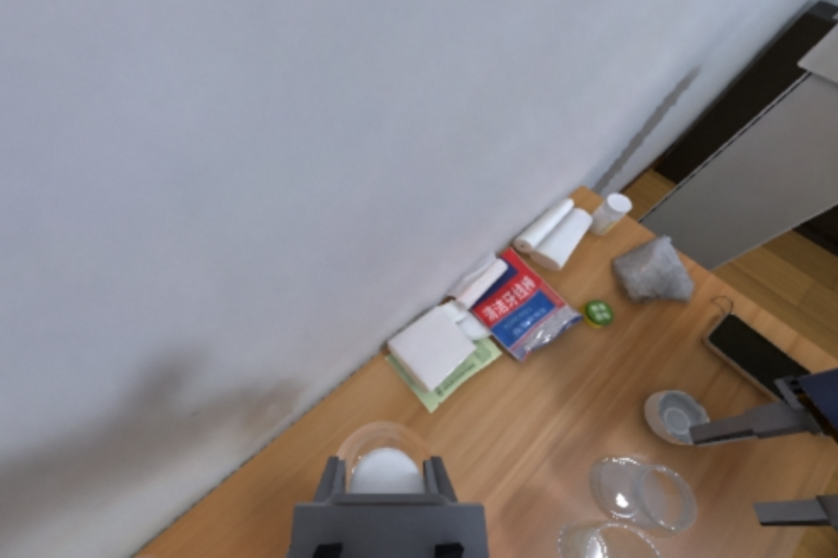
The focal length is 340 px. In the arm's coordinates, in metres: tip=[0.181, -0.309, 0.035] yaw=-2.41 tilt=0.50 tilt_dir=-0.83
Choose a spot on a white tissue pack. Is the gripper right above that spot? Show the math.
White tissue pack: pixel (442, 344)
Spot straight below the gripper: (384, 476)
Offset right in the image ≈ 0.081 m
Offset up in the image ≈ 0.138 m
Image right, in the arm's axes = (cos(yaw), sin(yaw)) = (cos(-2.41), sin(-2.41)) = (-0.744, -0.668)
Image up, in the arm's axes = (-sin(yaw), cos(yaw)) = (0.668, -0.744)
Move = offset right * image right + offset up * image up = 0.081 * (-0.744, -0.668) + 0.138 * (0.668, -0.744) = (0.032, -0.157) m
New position = tip + move = (0.181, -0.309) + (0.032, -0.157) = (0.213, -0.466) m
Distance to move = sqrt(0.032^2 + (-0.157)^2) = 0.160 m
Lined up (within 0.02 m)? 0.160 >= 0.02, so no
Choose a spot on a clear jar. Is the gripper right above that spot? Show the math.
Clear jar: pixel (652, 508)
Spot straight below the gripper: (384, 476)
Offset right in the image ≈ 0.306 m
Offset up in the image ≈ -0.046 m
Image right, in the arm's axes = (cos(yaw), sin(yaw)) = (cos(-2.41), sin(-2.41)) = (-0.744, -0.668)
Image up, in the arm's axes = (-sin(yaw), cos(yaw)) = (0.668, -0.744)
Move = offset right * image right + offset up * image up = 0.306 * (-0.744, -0.668) + (-0.046) * (0.668, -0.744) = (-0.258, -0.170) m
New position = tip + move = (0.181, -0.309) + (-0.258, -0.170) = (-0.077, -0.479) m
Distance to move = sqrt((-0.258)^2 + (-0.170)^2) = 0.309 m
Lined up (within 0.02 m)? 0.309 >= 0.02, so no
